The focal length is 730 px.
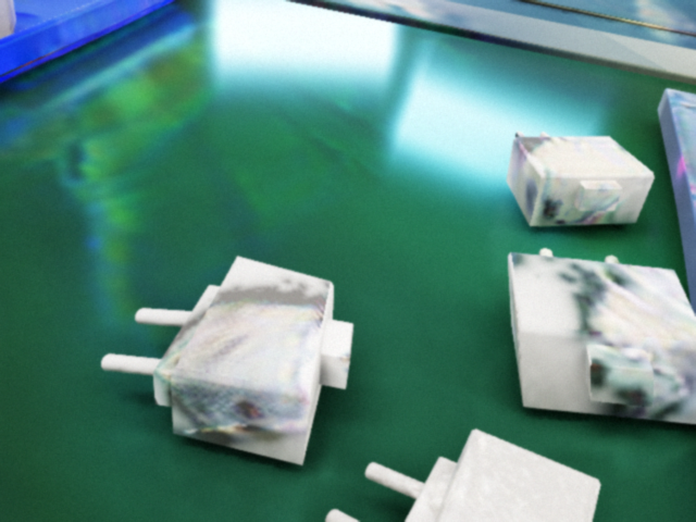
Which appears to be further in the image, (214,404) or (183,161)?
(183,161)

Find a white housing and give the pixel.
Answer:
(248, 357)

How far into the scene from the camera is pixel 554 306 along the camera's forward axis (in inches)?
7.86

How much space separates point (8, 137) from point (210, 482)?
19.2cm

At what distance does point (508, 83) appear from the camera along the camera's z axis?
403mm

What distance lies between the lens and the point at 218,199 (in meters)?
0.278

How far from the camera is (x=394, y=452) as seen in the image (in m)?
0.190

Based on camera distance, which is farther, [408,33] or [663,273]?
[408,33]

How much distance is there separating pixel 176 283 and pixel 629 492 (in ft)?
0.481

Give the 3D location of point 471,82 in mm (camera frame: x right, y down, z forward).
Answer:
(68, -98, 399)

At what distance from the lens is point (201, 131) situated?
0.321 m

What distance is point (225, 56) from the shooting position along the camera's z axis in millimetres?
392

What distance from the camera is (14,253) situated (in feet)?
0.784

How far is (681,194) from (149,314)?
0.700ft

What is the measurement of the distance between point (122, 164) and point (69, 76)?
9.0 cm

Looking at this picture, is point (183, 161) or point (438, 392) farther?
point (183, 161)

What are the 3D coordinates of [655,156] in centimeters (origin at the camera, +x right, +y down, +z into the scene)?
(14.7, -5.0, 34.9)

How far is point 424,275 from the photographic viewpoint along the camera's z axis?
0.253m
